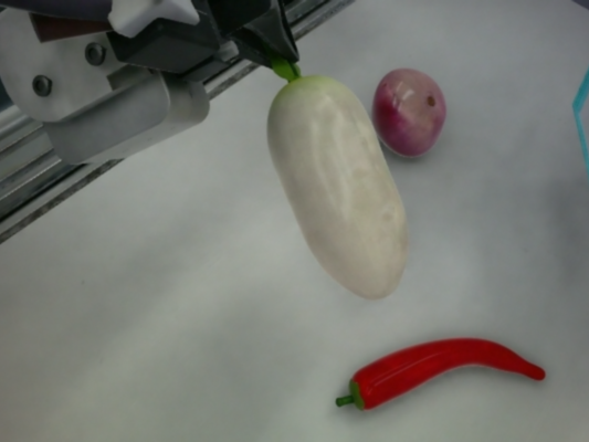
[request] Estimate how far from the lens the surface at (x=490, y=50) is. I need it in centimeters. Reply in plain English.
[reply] The distance between the lens and the surface at (x=490, y=50) is 57.6cm.
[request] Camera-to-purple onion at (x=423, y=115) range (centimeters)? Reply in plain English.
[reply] The camera is separated from the purple onion at (x=423, y=115) by 44.2cm.
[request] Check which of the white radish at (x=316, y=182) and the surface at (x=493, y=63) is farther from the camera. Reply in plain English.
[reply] Seen from the camera, of the white radish at (x=316, y=182) and the surface at (x=493, y=63) the further one is the surface at (x=493, y=63).
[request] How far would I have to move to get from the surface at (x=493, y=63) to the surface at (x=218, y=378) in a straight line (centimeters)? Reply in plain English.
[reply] The real-world distance between the surface at (x=493, y=63) and the surface at (x=218, y=378) is approximately 47.7cm.
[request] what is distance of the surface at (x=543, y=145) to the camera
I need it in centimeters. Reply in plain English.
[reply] The photo places the surface at (x=543, y=145) at a depth of 50.9cm.
